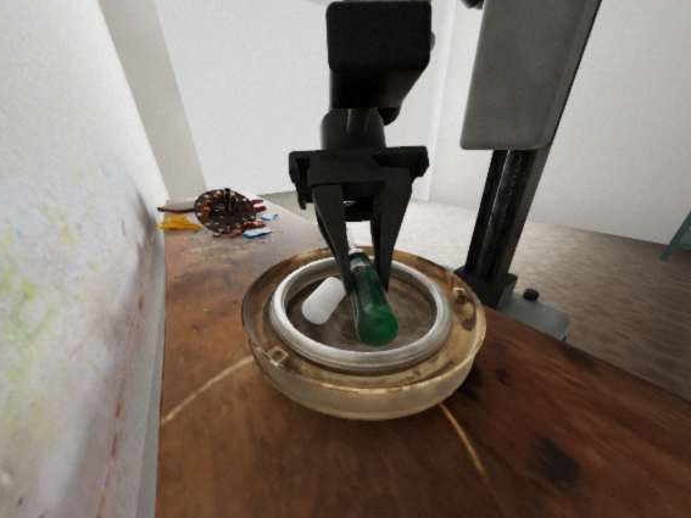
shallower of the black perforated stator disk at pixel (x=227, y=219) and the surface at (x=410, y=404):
The surface at (x=410, y=404)
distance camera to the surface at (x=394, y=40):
3.6 inches
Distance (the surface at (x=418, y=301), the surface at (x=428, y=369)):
4.2 inches
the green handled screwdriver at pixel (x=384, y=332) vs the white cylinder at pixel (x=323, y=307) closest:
The green handled screwdriver
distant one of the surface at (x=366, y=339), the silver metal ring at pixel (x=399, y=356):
The silver metal ring at pixel (x=399, y=356)
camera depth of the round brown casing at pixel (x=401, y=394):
5.1 inches
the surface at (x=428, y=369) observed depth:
6.0 inches
